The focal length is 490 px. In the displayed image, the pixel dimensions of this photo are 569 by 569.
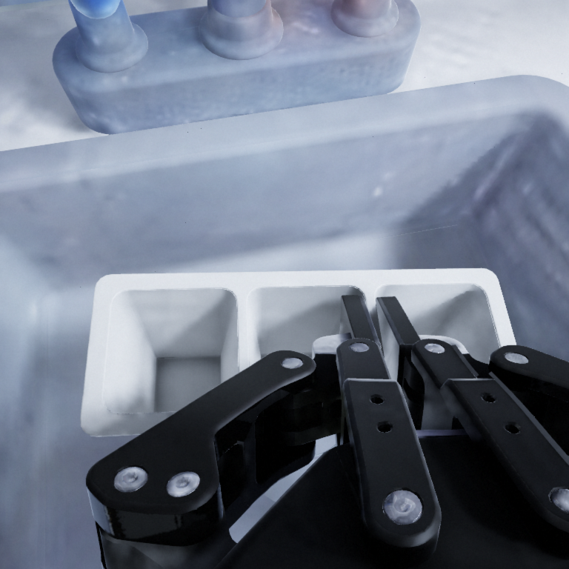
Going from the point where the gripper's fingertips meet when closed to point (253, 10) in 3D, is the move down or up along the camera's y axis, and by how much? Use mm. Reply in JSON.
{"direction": "up", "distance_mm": 100}

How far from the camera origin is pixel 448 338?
0.142 meters

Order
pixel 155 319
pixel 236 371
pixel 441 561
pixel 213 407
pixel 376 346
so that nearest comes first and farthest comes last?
pixel 441 561, pixel 213 407, pixel 376 346, pixel 236 371, pixel 155 319

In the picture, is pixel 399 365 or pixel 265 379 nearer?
pixel 265 379

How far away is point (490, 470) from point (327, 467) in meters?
0.028

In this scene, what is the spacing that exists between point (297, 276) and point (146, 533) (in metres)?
0.100

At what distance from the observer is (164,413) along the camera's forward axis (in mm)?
142

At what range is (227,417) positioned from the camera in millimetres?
98

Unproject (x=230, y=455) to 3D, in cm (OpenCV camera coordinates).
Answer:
(-1.2, 3.7, 10.6)

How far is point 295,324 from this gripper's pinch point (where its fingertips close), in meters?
0.028

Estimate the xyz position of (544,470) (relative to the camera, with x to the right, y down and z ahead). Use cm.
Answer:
(4.1, 3.0, 7.8)

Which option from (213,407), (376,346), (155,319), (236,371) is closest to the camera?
(213,407)

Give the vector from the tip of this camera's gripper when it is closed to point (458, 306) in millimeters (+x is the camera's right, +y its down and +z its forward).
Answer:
(37, -5, 11)

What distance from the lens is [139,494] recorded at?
0.080 metres

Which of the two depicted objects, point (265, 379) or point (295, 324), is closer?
point (265, 379)

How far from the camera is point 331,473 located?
0.284ft

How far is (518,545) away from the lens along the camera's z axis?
72 millimetres

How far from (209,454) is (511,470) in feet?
0.166

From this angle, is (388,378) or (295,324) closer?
(388,378)

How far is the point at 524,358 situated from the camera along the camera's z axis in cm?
11.9

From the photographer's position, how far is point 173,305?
0.168 metres

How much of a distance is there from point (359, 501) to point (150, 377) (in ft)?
0.430

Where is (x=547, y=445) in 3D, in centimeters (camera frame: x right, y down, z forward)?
(4.5, 2.8, 8.4)

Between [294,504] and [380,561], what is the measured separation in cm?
1.7

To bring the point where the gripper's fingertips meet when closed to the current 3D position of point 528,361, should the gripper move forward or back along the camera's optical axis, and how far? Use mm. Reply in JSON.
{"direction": "back", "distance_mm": 53}

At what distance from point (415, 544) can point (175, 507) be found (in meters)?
0.037

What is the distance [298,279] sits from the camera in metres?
0.165
